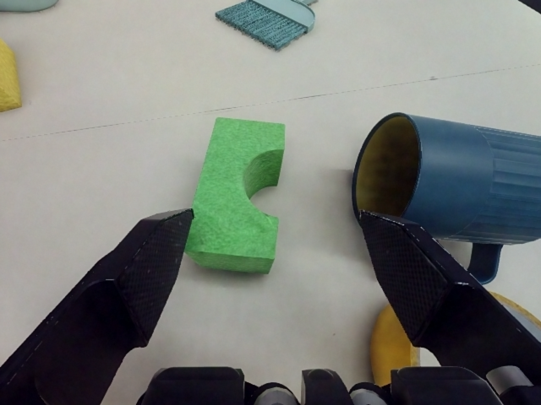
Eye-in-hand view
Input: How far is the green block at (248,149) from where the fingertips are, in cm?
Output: 6.0
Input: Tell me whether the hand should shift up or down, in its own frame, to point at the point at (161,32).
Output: up
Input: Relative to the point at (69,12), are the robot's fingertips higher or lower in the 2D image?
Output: lower
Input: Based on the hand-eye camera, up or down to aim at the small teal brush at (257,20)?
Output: up
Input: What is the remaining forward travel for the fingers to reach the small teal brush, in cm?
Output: 30.8
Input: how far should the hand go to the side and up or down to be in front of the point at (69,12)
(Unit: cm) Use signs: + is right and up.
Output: (-27.2, 13.4)
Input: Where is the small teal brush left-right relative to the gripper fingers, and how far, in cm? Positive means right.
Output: -1.5
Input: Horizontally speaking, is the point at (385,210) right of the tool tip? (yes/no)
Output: yes
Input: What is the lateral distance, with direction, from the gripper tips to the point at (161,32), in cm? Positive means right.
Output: -14.2
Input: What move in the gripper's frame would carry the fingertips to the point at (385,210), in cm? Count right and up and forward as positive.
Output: (9.5, -4.0, 6.5)
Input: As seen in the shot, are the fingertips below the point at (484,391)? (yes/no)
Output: no
